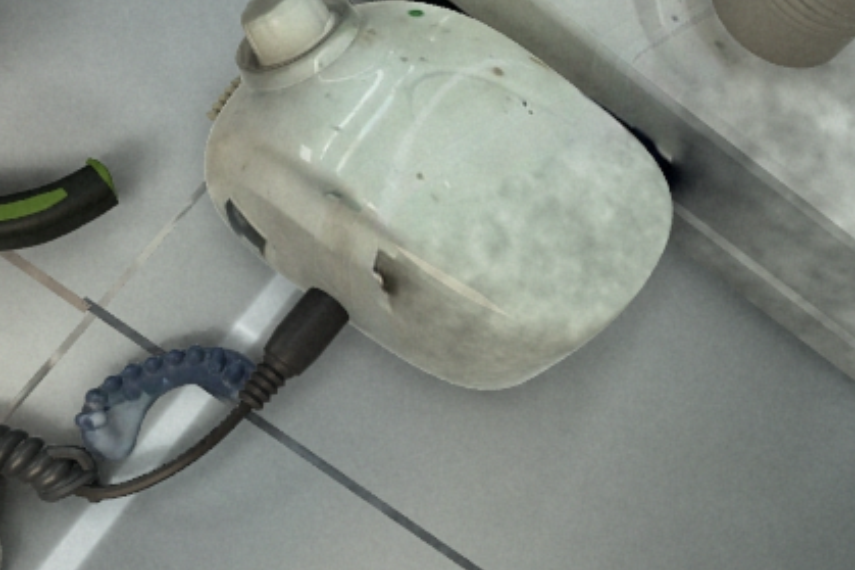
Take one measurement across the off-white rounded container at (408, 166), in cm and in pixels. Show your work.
Physical span ≈ 14.6 cm
Edge pixels: (238, 48), (620, 313)
Span in the image = √((620 − 238)² + (313 − 48)²) = 465 px
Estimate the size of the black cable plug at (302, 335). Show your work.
Physical span ≈ 4.3 cm
Edge pixels: (247, 402), (334, 298)
Span in the image = √((334 − 247)² + (402 − 298)²) = 136 px
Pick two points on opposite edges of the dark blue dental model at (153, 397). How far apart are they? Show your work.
Physical span ≈ 5.6 cm
Edge pixels: (79, 434), (243, 353)
Span in the image = √((243 − 79)² + (434 − 353)²) = 183 px
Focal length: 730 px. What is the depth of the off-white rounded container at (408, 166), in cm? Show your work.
Distance = focal length × physical span / span in the image = 730 × 14.6 / 465 = 22.9 cm
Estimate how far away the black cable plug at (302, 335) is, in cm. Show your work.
Distance = focal length × physical span / span in the image = 730 × 4.3 / 136 = 23.1 cm
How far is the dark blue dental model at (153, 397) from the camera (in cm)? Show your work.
Distance = focal length × physical span / span in the image = 730 × 5.6 / 183 = 22.3 cm
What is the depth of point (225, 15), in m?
0.279
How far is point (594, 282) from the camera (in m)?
0.220
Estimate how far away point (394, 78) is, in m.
0.218
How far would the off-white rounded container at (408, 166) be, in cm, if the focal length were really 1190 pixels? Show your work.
Distance = focal length × physical span / span in the image = 1190 × 14.6 / 465 = 37.4 cm
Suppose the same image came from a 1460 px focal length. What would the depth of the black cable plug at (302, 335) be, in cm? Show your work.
Distance = focal length × physical span / span in the image = 1460 × 4.3 / 136 = 46.2 cm
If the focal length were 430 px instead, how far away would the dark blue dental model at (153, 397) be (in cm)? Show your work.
Distance = focal length × physical span / span in the image = 430 × 5.6 / 183 = 13.2 cm
